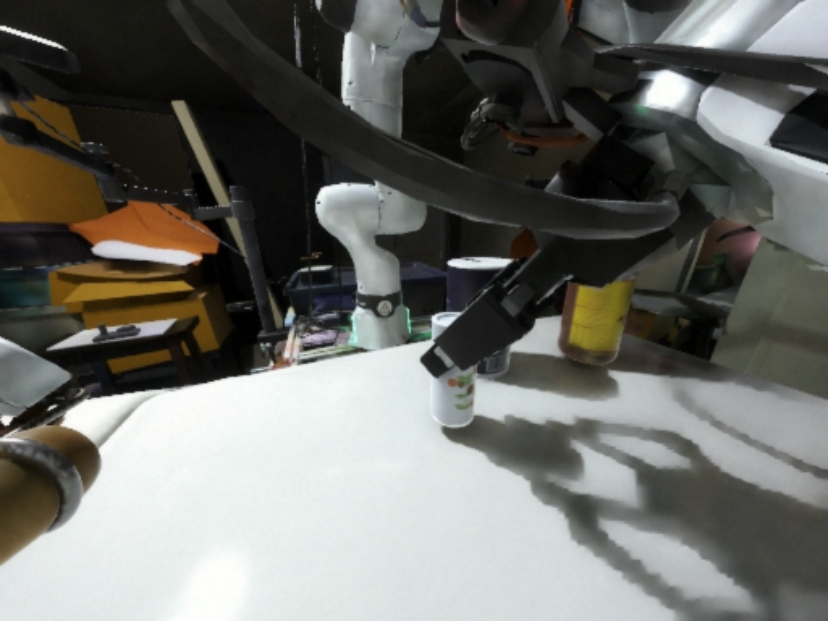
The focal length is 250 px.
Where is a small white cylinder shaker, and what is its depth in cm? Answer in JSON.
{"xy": [460, 397], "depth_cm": 20.7}
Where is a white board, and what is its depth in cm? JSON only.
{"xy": [76, 338], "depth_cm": 98.6}
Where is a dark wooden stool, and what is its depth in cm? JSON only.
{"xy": [94, 351], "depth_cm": 95.5}
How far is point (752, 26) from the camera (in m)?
0.075
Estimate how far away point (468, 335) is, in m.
0.134
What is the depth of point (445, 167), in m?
0.030
